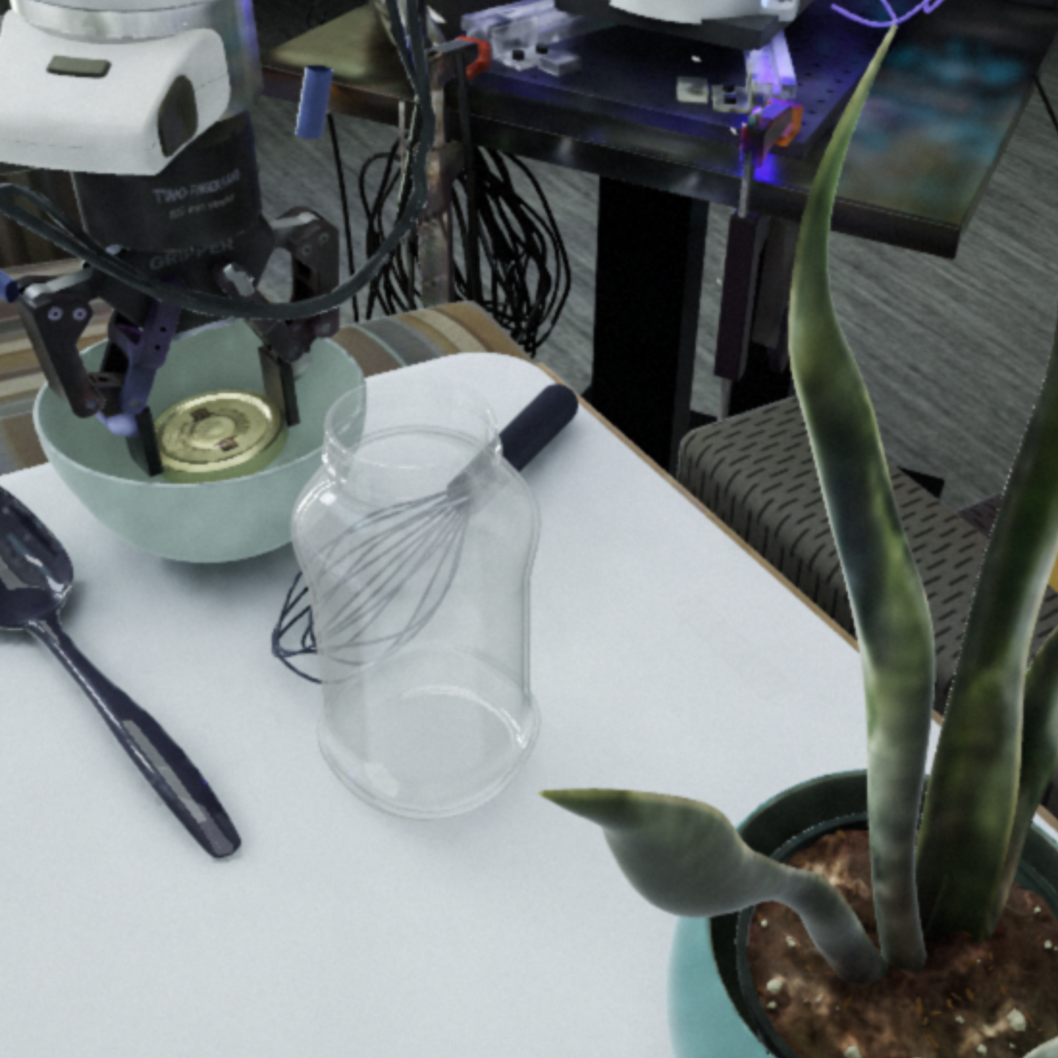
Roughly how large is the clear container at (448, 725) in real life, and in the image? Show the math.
Physical size ~ 17.5 cm
Edge pixels: (416, 375), (416, 820)
Size in pixels = 820 - 375 = 445 px
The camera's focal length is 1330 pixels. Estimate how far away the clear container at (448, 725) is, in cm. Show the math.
Depth = focal length * physical size / size in pixels = 1330 * 17.5 / 445 = 52.3 cm
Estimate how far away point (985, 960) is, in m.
0.400
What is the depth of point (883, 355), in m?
2.230
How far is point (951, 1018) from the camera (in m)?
0.388
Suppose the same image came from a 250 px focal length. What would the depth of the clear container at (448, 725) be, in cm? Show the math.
Depth = focal length * physical size / size in pixels = 250 * 17.5 / 445 = 9.8 cm
